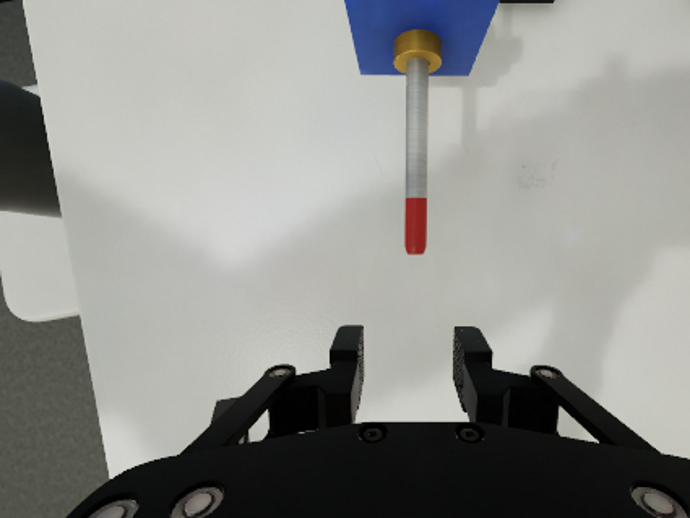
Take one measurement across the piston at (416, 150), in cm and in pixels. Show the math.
True span: about 6.9 cm
Endpoints: (415, 254), (417, 56)
Span in the image = sqrt((417 - 415)^2 + (254 - 56)^2) = 198 px
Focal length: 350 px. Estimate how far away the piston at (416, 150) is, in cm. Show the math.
Depth = focal length * true span / span in the image = 350 * 6.9 / 198 = 12.2 cm
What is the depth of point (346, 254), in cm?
22.4
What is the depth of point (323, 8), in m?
0.225
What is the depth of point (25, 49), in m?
0.972
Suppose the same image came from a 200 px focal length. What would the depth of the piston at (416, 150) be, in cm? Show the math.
Depth = focal length * true span / span in the image = 200 * 6.9 / 198 = 7.0 cm
